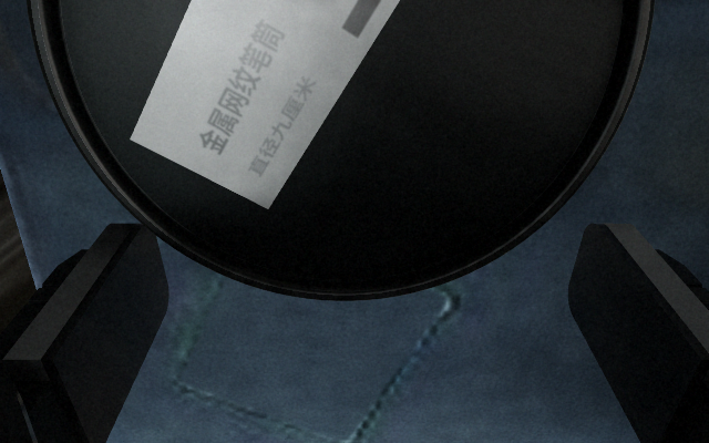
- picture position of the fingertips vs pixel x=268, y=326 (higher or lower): higher
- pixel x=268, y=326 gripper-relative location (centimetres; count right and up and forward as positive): -4.0, -9.0, +7.0
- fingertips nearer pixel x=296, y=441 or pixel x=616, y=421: pixel x=296, y=441
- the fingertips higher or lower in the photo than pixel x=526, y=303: higher
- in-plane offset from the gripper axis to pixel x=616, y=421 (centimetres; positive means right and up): +12.2, -14.7
